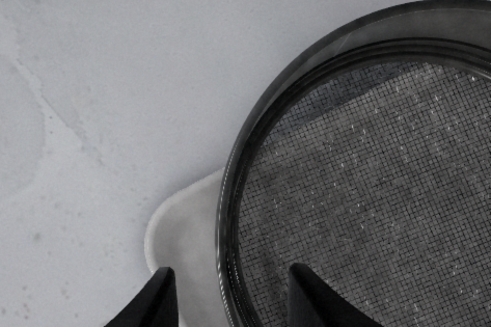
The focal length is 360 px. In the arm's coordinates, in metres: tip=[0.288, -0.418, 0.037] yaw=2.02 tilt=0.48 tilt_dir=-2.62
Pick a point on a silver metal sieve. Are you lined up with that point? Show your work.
Silver metal sieve: at (457, 26)
Spot straight below the gripper: (235, 272)
Error right in the picture: about 0.109 m
Error up in the picture: about 0.113 m
Picture right, in the arm's axes = (cos(yaw), sin(yaw)) = (cos(2.02), sin(2.02)) = (-0.434, 0.901)
Picture up, in the arm's axes = (-sin(yaw), cos(yaw)) = (-0.901, -0.434)
Move = error right * picture right + error up * picture up = 0.109 * (-0.434, 0.901) + 0.113 * (-0.901, -0.434) = (-0.149, 0.049) m
Goal = tip + move = (0.288, -0.418) + (-0.149, 0.049) = (0.139, -0.369) m
Length of the move = sqrt((-0.149)^2 + 0.049^2) = 0.157 m
Lined up (within 0.02 m)? 0.157 >= 0.02, so no
